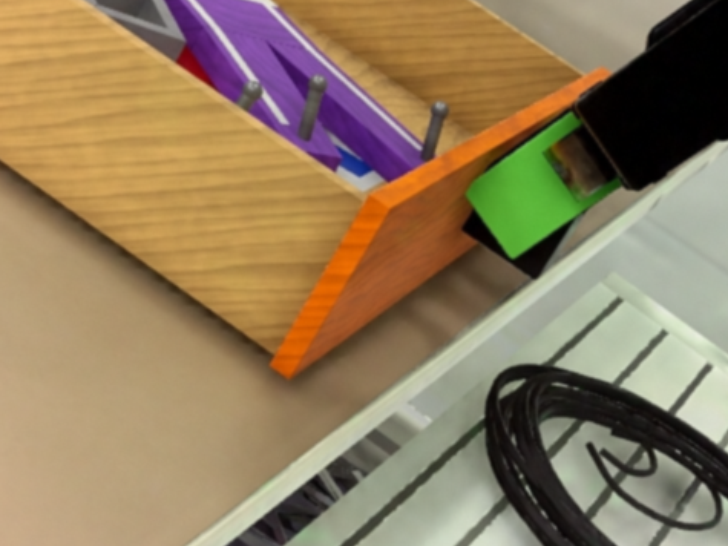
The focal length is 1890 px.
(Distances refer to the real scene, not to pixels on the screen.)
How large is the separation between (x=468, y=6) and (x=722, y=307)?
1.686m

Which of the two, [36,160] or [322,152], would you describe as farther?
[322,152]

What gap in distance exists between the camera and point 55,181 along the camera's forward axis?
460 mm

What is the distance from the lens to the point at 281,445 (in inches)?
16.64

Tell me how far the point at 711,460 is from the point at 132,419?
0.536m

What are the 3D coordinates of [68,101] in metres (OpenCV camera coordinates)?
(-0.071, -0.041, 0.454)

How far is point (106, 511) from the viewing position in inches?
14.49

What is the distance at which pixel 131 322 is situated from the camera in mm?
436

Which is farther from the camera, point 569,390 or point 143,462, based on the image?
point 569,390

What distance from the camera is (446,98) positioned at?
0.640 metres

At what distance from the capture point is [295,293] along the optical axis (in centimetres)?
44.4

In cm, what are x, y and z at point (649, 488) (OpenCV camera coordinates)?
(12.9, 9.8, 85.6)

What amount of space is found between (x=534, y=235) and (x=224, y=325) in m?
0.093

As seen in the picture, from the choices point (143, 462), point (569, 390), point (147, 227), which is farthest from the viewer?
point (569, 390)

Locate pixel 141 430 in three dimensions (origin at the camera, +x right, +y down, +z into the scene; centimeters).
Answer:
(-4.7, 3.3, 39.9)

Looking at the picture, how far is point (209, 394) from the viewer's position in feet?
1.397

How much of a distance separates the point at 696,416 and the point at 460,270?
16.74 inches

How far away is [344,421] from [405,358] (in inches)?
1.95

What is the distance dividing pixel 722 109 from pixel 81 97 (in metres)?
0.151

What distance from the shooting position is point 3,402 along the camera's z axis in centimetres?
38.2

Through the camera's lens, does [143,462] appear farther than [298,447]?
No

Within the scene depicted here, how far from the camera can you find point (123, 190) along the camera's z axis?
454 mm

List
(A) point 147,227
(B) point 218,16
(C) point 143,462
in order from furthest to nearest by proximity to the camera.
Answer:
(B) point 218,16
(A) point 147,227
(C) point 143,462
